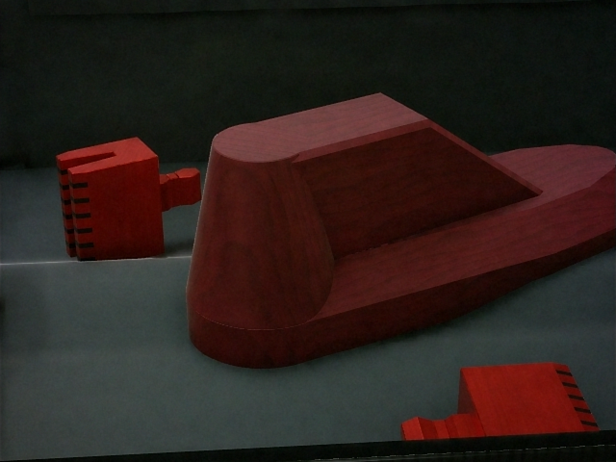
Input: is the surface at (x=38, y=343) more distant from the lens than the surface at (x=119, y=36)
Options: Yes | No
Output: No
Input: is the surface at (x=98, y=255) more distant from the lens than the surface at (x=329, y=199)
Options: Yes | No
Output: Yes
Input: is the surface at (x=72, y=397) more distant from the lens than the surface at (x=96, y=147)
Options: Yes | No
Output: No
